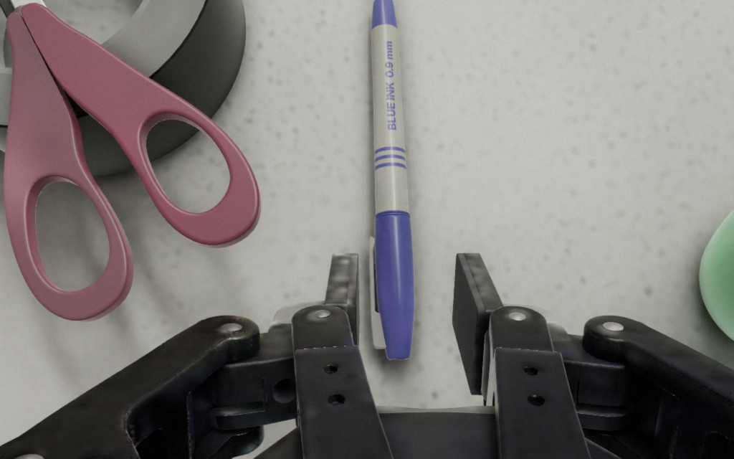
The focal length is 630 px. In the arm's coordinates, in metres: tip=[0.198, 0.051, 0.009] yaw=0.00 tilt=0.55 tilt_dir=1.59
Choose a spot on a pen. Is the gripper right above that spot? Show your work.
Pen: at (388, 168)
Spot straight below the gripper: (401, 300)
Error right in the image ≈ -0.004 m
Error up in the image ≈ 0.047 m
Image right, in the arm's axes = (cos(yaw), sin(yaw)) = (cos(0.00), sin(0.00)) = (1.000, 0.000)
Image up, in the arm's axes = (-sin(yaw), cos(yaw)) = (0.000, 1.000)
Move = error right * image right + error up * image up = -0.004 * (1.000, 0.000) + 0.047 * (0.000, 1.000) = (-0.004, 0.047) m
Target = tip + move = (0.198, 0.051) + (-0.004, 0.047) = (0.194, 0.098) m
Length of the move = sqrt((-0.004)^2 + 0.047^2) = 0.047 m
Lined up (within 0.02 m)? 0.047 >= 0.02, so no
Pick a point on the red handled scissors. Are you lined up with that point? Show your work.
Red handled scissors: at (69, 51)
Spot straight below the gripper: (401, 300)
Error right in the image ≈ -0.099 m
Error up in the image ≈ 0.069 m
Image right, in the arm's axes = (cos(yaw), sin(yaw)) = (cos(0.00), sin(0.00)) = (1.000, 0.000)
Image up, in the arm's axes = (-sin(yaw), cos(yaw)) = (0.000, 1.000)
Move = error right * image right + error up * image up = -0.099 * (1.000, 0.000) + 0.069 * (0.000, 1.000) = (-0.099, 0.069) m
Target = tip + move = (0.198, 0.051) + (-0.099, 0.069) = (0.099, 0.120) m
Length of the move = sqrt((-0.099)^2 + 0.069^2) = 0.121 m
Lined up (within 0.02 m)? 0.121 >= 0.02, so no
